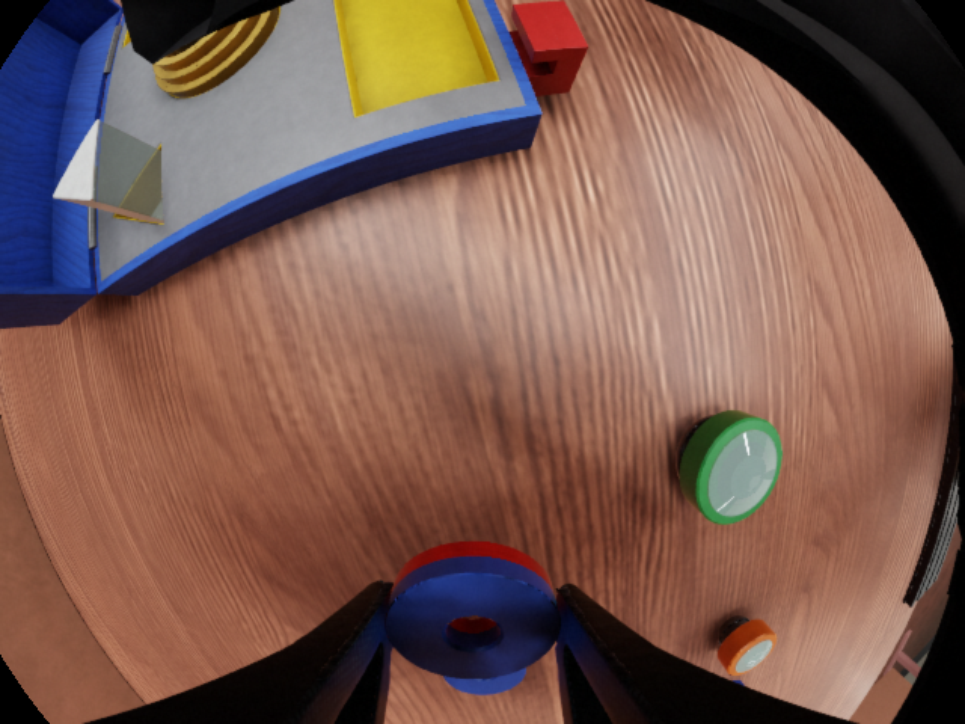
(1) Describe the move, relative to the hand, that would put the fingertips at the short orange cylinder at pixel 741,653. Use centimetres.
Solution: 13.1 cm right, 9.4 cm down and 2.6 cm forward in the gripper frame.
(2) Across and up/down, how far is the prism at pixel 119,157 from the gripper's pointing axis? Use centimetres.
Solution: The sideways and vertical offset from the gripper's axis to the prism at pixel 119,157 is 11.7 cm left and 12.2 cm up.
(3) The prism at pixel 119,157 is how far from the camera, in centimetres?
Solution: It's roughly 7.5 cm from the lens.
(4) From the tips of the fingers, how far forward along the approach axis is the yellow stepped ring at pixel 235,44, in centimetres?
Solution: About 3.9 cm.
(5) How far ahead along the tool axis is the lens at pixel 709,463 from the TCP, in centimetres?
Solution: 3.4 cm or so.
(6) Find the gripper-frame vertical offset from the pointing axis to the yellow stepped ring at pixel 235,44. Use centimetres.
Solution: The TCP, moving up or down in the gripper frame to center on the yellow stepped ring at pixel 235,44, needs to go 16.7 cm up.
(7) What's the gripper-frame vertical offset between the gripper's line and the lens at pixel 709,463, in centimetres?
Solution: 1.7 cm up in the tool frame.
